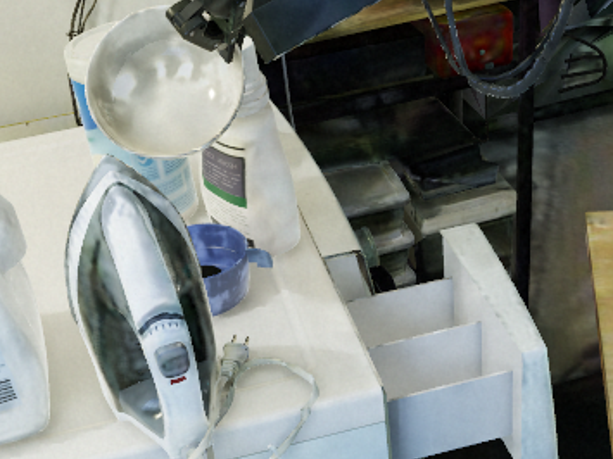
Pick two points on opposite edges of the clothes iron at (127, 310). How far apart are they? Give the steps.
Real size ≈ 11.4 cm
Endpoints: (76, 323), (207, 292)
Apparent size = √((207 − 76)² + (323 − 292)²) = 135 px
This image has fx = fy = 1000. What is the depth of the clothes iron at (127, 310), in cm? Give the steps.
Distance from the camera = focal length × real size ÷ apparent size = 1000 × 11.4 ÷ 135 = 84.4 cm
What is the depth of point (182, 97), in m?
0.914
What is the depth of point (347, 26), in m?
1.796
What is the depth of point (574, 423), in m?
2.265
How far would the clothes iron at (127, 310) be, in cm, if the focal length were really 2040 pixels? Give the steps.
Distance from the camera = focal length × real size ÷ apparent size = 2040 × 11.4 ÷ 135 = 172.3 cm
